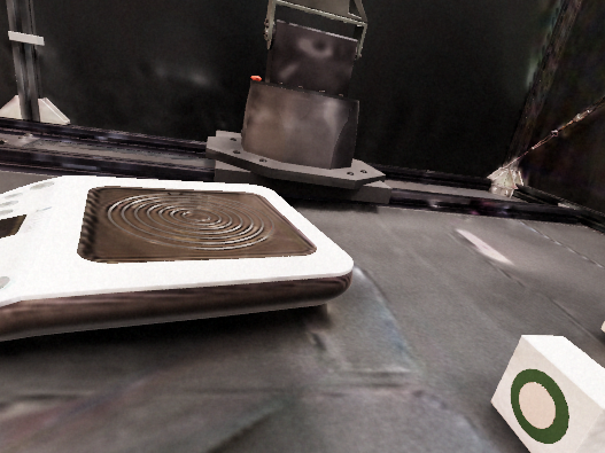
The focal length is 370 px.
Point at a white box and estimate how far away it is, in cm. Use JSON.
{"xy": [579, 397], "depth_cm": 12.3}
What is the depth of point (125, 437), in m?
0.120
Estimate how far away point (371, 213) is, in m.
0.403
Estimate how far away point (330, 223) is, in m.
0.353
